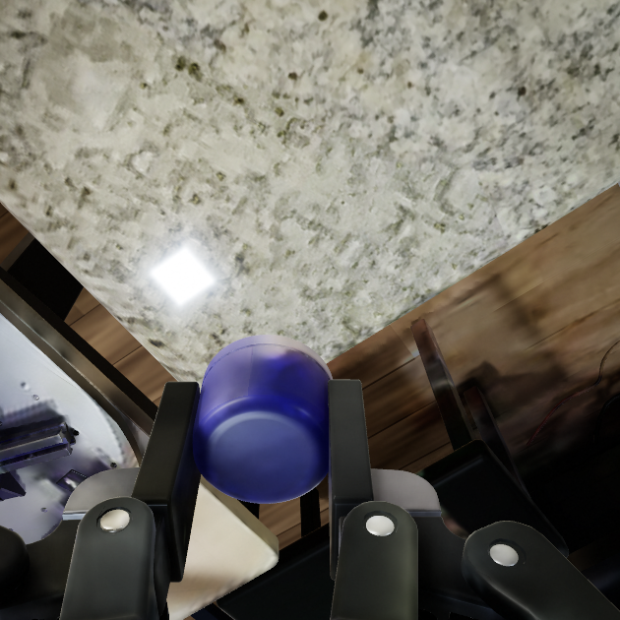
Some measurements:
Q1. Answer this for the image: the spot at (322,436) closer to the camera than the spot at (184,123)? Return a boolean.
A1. true

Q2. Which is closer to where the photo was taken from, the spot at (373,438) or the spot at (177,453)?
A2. spot at (177,453)

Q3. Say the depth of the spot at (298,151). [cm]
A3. 38.2

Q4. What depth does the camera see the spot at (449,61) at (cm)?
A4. 36.2

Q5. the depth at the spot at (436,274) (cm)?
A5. 42.1

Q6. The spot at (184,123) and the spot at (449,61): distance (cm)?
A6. 14.7

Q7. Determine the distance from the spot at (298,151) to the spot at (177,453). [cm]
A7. 28.2

